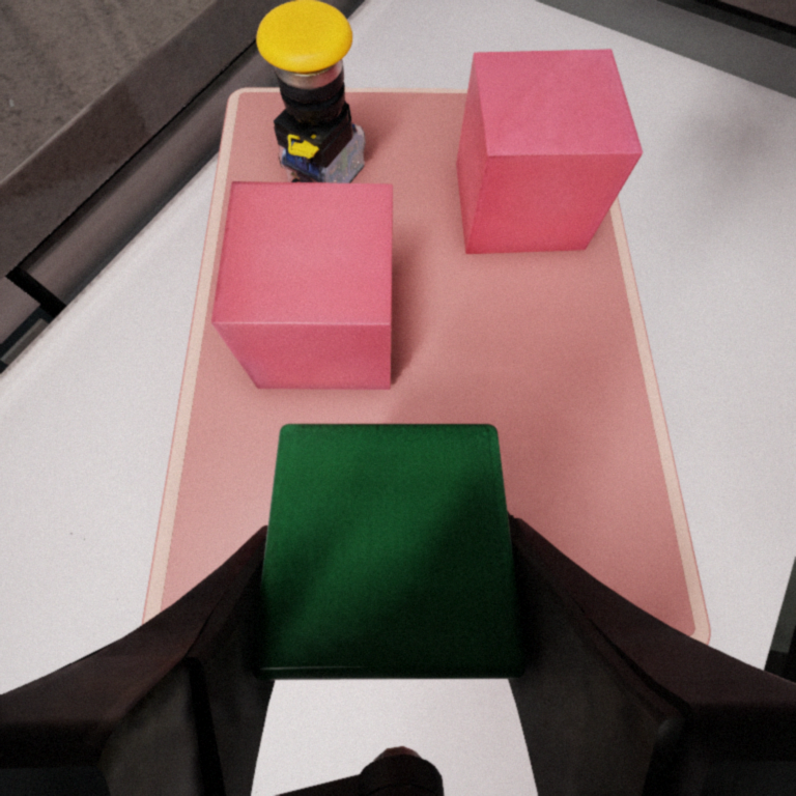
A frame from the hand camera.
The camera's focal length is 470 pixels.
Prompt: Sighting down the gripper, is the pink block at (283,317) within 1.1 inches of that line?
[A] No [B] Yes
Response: [A]

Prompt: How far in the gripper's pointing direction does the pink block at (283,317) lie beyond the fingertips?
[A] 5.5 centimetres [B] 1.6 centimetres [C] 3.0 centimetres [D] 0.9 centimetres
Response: [A]

